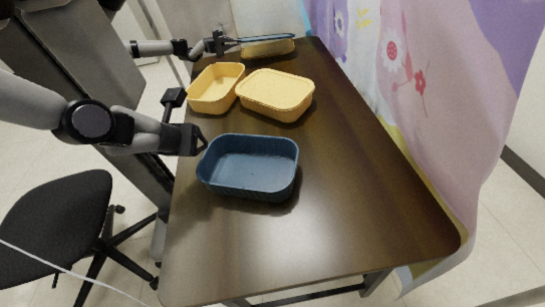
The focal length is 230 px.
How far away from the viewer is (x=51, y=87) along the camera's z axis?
0.60 m

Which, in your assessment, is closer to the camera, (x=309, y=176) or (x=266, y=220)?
(x=266, y=220)

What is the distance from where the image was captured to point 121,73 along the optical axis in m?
0.62

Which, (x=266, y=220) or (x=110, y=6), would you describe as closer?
(x=266, y=220)

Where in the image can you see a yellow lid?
(267, 93)

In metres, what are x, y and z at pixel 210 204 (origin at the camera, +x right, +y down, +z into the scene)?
(-0.154, 0.125, 0.578)

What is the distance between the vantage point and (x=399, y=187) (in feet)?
1.77

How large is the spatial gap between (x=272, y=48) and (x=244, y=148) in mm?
626

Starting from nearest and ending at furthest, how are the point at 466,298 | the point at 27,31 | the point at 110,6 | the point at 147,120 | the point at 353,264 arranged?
the point at 147,120 → the point at 353,264 → the point at 27,31 → the point at 110,6 → the point at 466,298

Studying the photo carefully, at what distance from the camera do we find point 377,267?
0.44 meters

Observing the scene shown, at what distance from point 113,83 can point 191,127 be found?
30.7 cm

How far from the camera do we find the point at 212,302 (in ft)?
1.44

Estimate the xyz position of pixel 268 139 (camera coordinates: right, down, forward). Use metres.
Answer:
(-0.011, -0.037, 0.614)

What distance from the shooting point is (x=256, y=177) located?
610 millimetres

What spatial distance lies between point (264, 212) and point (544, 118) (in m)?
1.49

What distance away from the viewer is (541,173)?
119.8 cm

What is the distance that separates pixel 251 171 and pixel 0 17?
54.8 cm

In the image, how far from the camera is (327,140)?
0.66m
